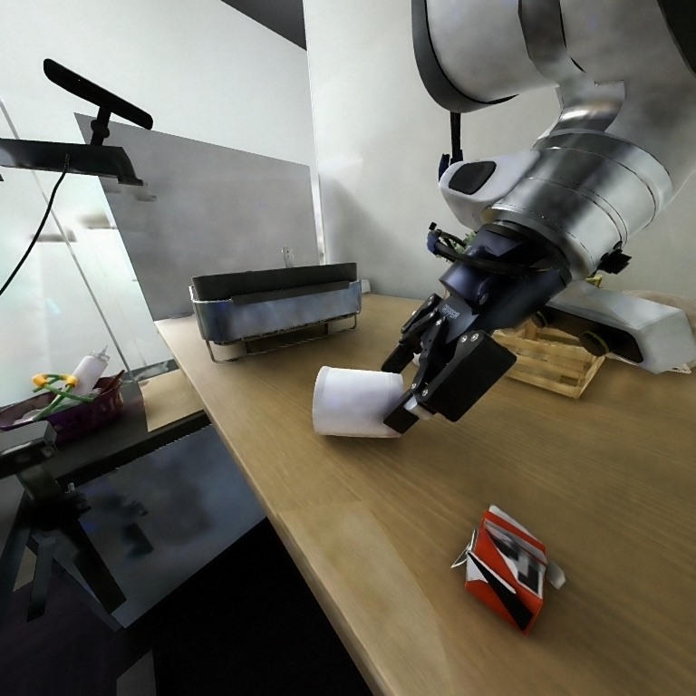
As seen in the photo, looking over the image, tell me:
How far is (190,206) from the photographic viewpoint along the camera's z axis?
0.780 metres

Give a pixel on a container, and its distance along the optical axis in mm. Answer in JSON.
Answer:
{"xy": [87, 372], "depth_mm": 612}

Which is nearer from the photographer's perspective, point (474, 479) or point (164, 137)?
point (474, 479)

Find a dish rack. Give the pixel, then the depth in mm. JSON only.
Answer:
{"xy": [307, 307], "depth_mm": 427}

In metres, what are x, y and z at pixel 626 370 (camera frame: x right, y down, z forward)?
(0.405, 0.032, 0.339)

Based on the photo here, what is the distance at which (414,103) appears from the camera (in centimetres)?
69.9

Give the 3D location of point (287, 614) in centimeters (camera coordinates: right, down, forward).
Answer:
(-17.2, 76.1, 66.4)

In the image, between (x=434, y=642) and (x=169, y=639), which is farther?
(x=169, y=639)

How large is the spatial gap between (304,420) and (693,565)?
0.293m

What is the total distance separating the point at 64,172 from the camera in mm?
444

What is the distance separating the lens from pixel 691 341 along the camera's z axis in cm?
13.6

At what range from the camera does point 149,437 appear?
1.844ft

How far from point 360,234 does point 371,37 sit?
21.86 inches

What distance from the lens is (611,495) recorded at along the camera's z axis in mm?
178

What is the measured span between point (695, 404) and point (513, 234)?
1.112ft

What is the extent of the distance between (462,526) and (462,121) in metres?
0.902

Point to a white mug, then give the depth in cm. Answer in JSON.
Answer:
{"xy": [360, 392], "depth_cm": 21.5}

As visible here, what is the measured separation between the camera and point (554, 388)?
29.6cm

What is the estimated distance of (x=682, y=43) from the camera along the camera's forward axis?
0.293 ft

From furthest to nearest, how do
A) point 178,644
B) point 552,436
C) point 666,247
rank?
point 178,644 > point 666,247 > point 552,436
